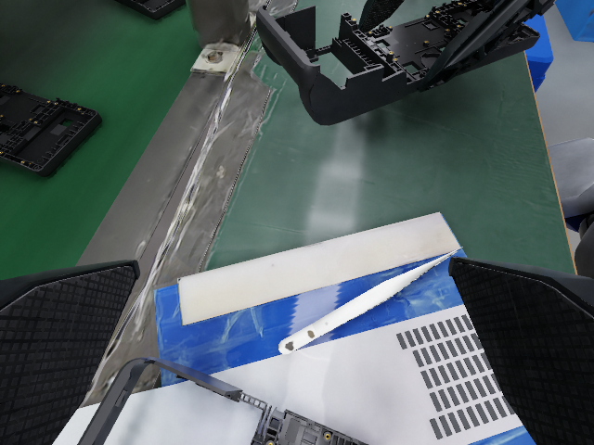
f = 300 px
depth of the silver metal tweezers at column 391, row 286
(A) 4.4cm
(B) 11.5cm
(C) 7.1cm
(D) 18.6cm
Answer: D
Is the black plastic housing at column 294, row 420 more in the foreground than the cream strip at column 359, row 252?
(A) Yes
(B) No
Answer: A
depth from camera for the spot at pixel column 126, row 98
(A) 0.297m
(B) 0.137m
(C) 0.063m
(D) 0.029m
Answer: A
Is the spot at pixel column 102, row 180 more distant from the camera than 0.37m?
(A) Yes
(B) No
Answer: B
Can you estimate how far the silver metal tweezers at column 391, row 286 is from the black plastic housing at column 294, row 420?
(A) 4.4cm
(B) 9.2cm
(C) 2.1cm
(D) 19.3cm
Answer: B
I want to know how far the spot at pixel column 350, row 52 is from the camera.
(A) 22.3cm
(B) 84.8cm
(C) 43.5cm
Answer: A
